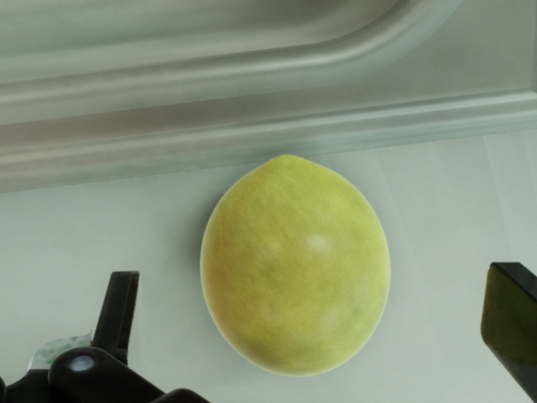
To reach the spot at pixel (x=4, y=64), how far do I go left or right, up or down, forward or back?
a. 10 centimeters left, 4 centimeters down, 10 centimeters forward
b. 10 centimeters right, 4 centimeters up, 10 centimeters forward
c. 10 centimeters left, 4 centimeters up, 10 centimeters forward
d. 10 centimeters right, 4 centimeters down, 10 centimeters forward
c
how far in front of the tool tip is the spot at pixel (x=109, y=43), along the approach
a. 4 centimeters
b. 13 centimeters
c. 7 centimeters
b
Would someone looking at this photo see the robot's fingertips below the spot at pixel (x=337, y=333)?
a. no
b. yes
a
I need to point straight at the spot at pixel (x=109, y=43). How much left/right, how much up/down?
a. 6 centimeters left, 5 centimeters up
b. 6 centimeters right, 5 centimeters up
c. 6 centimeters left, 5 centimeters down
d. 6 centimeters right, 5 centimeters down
a
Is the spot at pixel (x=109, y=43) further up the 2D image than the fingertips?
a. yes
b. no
a
